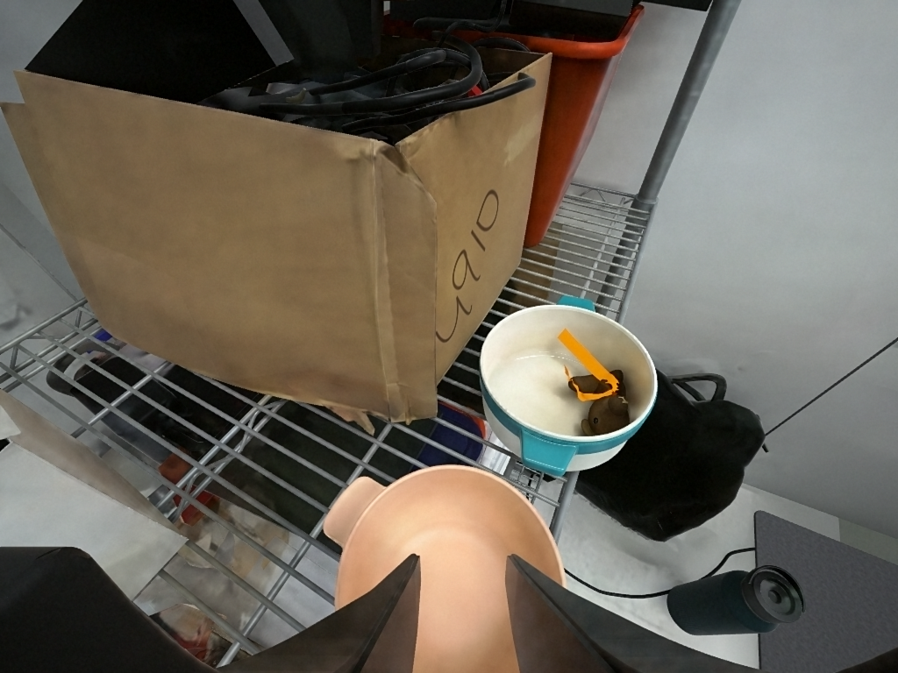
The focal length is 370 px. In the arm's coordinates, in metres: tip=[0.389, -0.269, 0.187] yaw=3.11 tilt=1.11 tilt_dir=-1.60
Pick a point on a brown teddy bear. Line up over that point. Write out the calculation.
Brown teddy bear: at (615, 407)
Where the gripper would land: (457, 616)
Offset right in the image ≈ 0.120 m
Offset up in the image ≈ 0.123 m
Image right, in the arm's axes = (cos(yaw), sin(yaw)) = (cos(3.11), sin(3.11)) = (-1.000, 0.032)
Image up, in the arm's axes = (-sin(yaw), cos(yaw)) = (-0.032, -1.000)
Move = offset right · image right + offset up · image up = 0.120 · (-1.000, 0.032) + 0.123 · (-0.032, -1.000) = (-0.124, -0.119) m
Target = tip + move = (0.389, -0.269) + (-0.124, -0.119) = (0.265, -0.388) m
Length of the move = √((-0.124)² + (-0.119)²) = 0.172 m
Lined up to begin with (within 0.02 m)? 0.172 ≥ 0.02, so no
